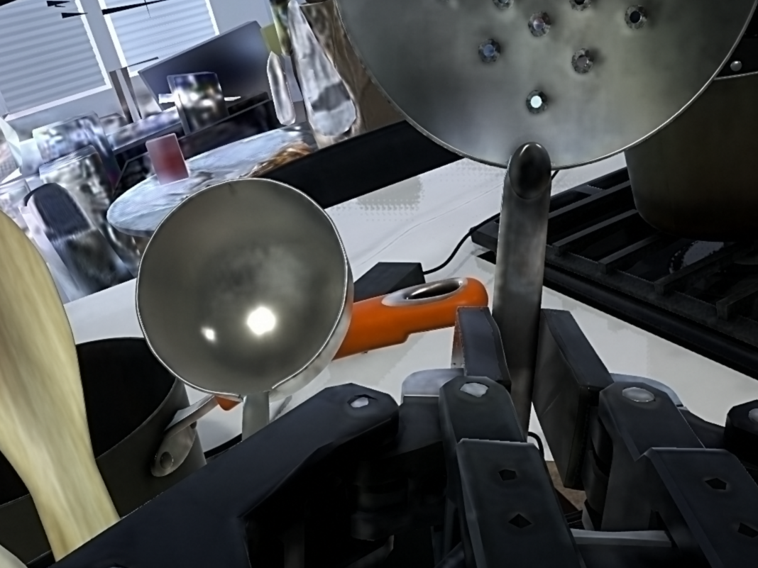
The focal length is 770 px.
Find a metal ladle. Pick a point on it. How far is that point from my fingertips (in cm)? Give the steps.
Where the fingertips would meet: at (507, 351), depth ≈ 17.1 cm
Metal ladle: at (216, 326), depth ≈ 26.8 cm
Forward = object depth - fingertip depth = 26.8 - 17.1 = 9.7 cm
Right of the fingertips ≈ -8.7 cm
Down from the fingertips ≈ 0.2 cm
Distance = √(forward² + right² + down²) = √(9.7² + (-8.7)² + 0.2²) = 13.0 cm
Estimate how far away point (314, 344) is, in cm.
26.3
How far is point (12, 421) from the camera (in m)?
0.22
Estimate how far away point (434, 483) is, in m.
0.13
